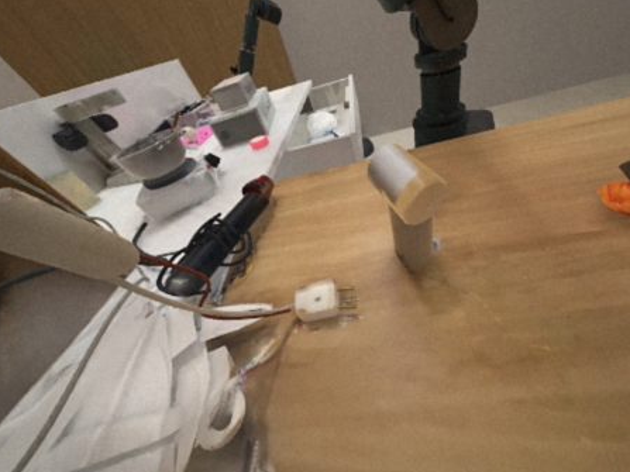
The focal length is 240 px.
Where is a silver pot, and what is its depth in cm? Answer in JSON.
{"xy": [167, 152], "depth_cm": 43.1}
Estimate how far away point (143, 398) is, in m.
0.18
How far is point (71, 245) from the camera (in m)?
0.10
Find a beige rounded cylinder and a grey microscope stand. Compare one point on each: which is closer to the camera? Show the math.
Beige rounded cylinder: at (79, 245), depth ≈ 10.1 cm
Grey microscope stand: at (88, 130), depth ≈ 64.8 cm
Compare the depths: 10.1 < 64.8
Answer: beige rounded cylinder
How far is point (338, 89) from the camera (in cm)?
116.2
